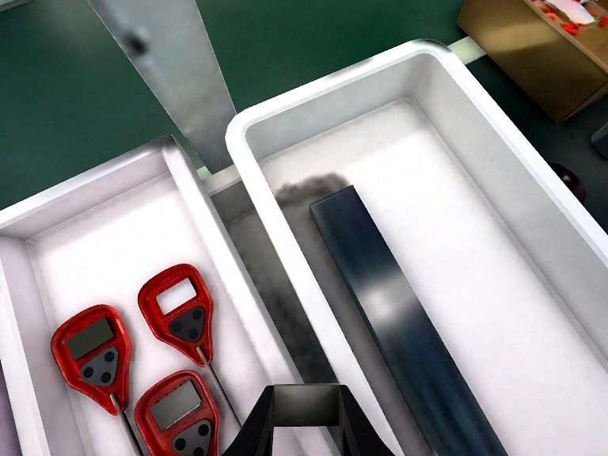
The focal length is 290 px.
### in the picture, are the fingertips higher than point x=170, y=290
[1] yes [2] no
2

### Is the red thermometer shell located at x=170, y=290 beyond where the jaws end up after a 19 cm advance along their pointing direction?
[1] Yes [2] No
2

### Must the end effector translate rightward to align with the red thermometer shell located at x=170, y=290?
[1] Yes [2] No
2

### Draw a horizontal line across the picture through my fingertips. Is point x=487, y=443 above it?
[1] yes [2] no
2

